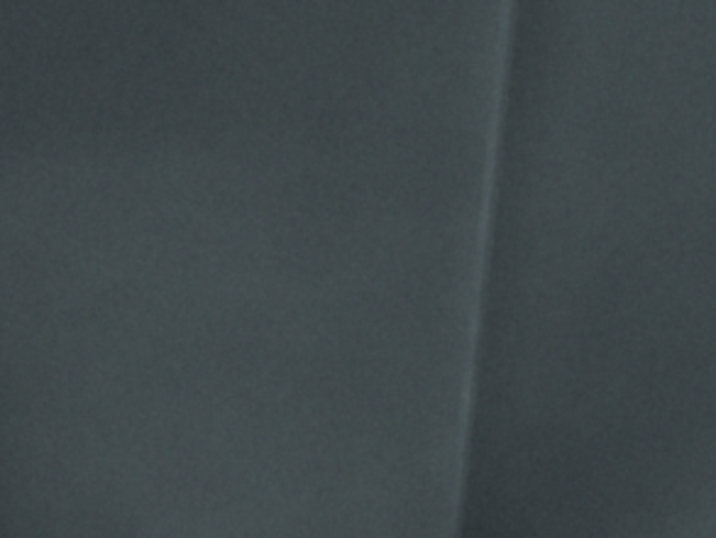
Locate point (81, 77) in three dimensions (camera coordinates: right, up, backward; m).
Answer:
(-0.012, 0.008, -0.078)

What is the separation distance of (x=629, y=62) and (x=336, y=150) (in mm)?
15

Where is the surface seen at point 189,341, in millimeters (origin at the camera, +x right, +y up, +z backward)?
(-8, -3, -85)

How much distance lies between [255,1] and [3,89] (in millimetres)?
11

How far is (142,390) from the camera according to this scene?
86 millimetres

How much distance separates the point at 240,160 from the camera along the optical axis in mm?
80

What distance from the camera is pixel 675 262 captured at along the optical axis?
91 mm

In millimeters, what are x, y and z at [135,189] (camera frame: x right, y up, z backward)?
(-10, 3, -81)

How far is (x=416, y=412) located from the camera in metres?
0.088

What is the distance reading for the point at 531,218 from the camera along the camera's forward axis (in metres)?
0.089

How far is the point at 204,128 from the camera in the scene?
0.079 m

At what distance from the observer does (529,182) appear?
8.8 cm

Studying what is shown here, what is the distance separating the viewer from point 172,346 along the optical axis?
85 mm

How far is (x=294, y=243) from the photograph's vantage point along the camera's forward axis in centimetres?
8.3

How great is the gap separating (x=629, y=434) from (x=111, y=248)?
30 millimetres
